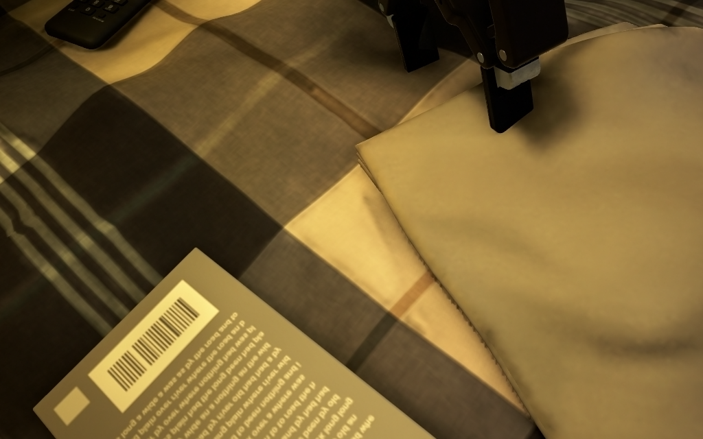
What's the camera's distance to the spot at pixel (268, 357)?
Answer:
25.3 centimeters.
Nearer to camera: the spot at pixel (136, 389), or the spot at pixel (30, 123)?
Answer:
The spot at pixel (136, 389).
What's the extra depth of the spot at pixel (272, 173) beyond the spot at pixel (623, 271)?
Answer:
8.5 centimeters.
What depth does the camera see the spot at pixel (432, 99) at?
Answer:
34.2 centimeters.
